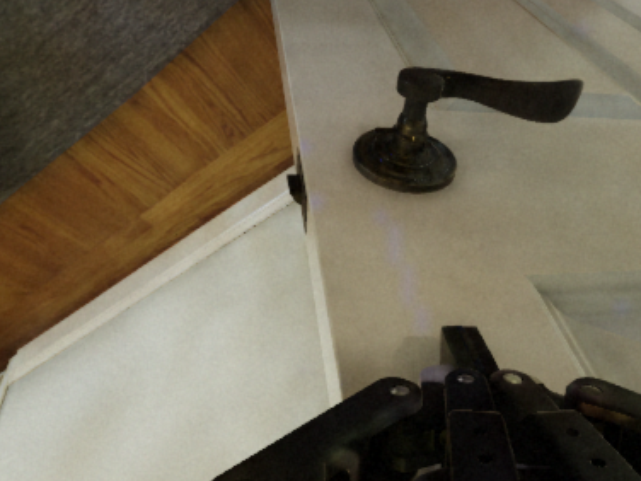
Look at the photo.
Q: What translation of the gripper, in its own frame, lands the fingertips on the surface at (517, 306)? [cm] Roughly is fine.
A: 4cm to the right, 0cm up, 5cm forward
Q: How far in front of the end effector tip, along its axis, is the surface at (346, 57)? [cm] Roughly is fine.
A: 27cm
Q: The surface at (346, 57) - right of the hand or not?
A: no
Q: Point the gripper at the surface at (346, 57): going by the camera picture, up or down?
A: up
